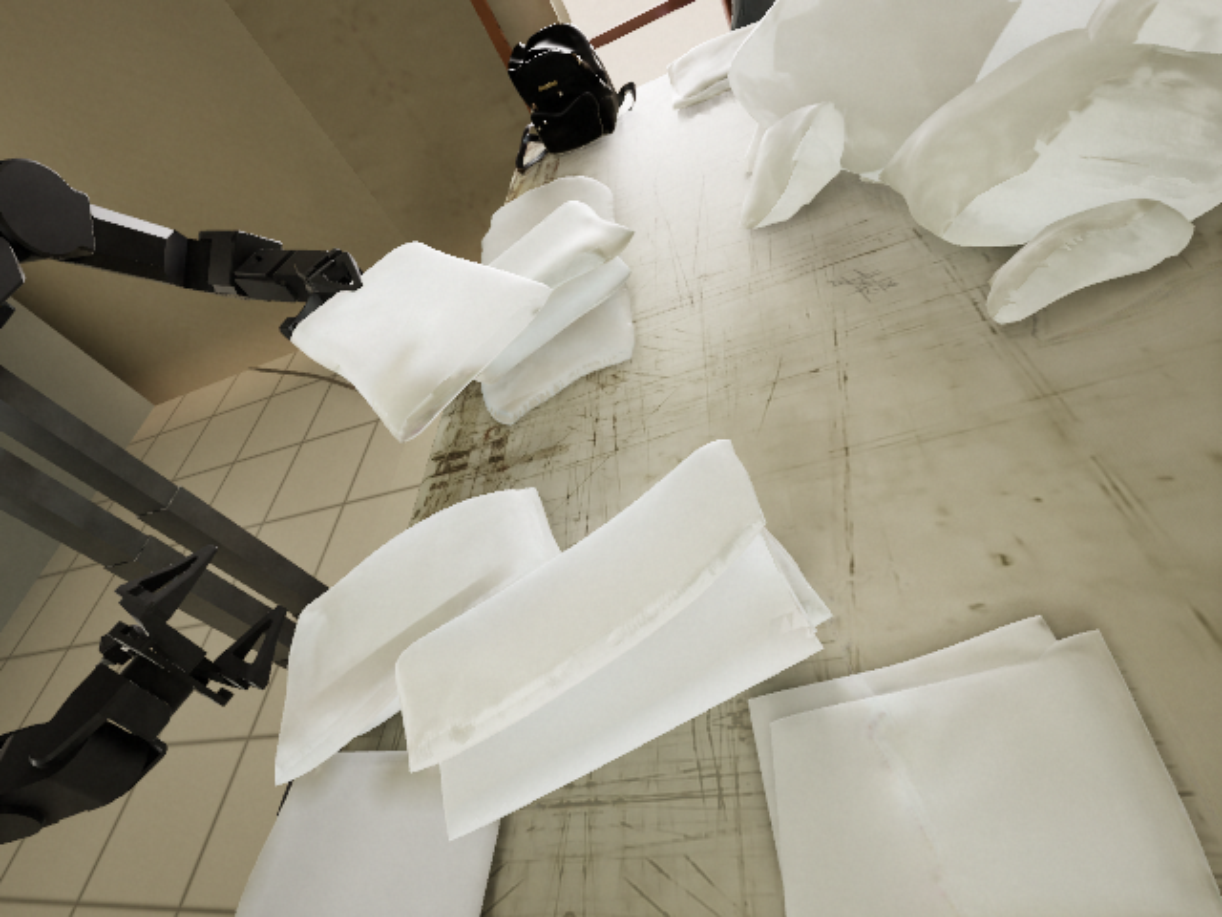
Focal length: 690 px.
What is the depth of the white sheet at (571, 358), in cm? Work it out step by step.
Actual span ≈ 29.3 cm
Endpoints: (492, 414), (631, 317)
Apparent span = sqrt((631 - 492)^2 + (414 - 317)^2) = 169 px
Depth = focal length * actual span / apparent span = 690 * 29.3 / 169 = 119.6 cm
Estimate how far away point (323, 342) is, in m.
0.854
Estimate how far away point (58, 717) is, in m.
0.555
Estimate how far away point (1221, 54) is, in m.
0.771
